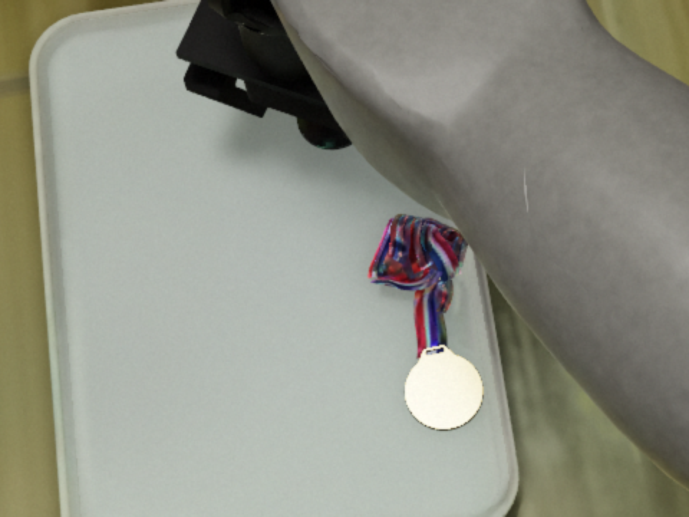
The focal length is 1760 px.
closer to camera: pixel (x=493, y=213) or pixel (x=401, y=349)?

pixel (x=493, y=213)

What distance is pixel (x=659, y=236) from the camera at? [centimeters] A rough figure will do.

56 cm

Say which is more distant from the camera: pixel (x=42, y=249) or pixel (x=662, y=435).

pixel (x=42, y=249)

Looking at this photo, what's the depth of pixel (x=649, y=364)? [centimeters] A rough figure will do.

56 cm

Please tell me the depth of pixel (x=584, y=246) as seen from the camera. [centimeters] A rough figure will do.

57 cm

How far apart are pixel (x=649, y=364) and pixel (x=401, y=349) in real space, point to point? [centimeters] A rough figure will do.

35 cm

